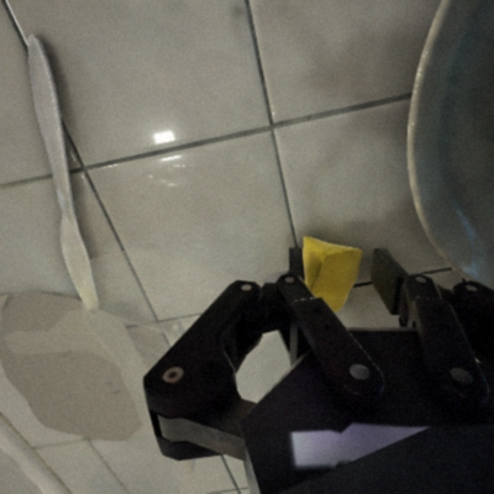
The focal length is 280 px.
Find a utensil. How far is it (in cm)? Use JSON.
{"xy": [82, 269], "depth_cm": 17.8}
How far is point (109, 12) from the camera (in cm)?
13.2
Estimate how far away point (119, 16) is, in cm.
13.3
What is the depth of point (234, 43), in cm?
13.8
